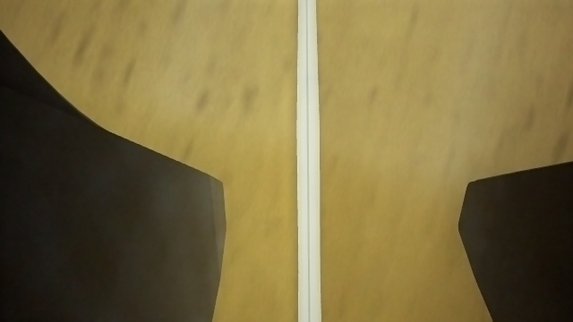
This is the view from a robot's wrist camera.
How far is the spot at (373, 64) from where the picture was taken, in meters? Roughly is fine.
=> Around 0.17 m
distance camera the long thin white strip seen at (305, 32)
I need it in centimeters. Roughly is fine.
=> Around 16 cm
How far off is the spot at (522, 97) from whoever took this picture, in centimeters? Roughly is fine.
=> Around 17 cm
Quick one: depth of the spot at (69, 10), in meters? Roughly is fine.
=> Around 0.17 m
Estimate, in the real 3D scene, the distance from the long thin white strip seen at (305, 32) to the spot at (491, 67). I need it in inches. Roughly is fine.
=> Around 2 in
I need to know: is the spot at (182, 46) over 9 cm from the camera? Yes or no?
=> Yes
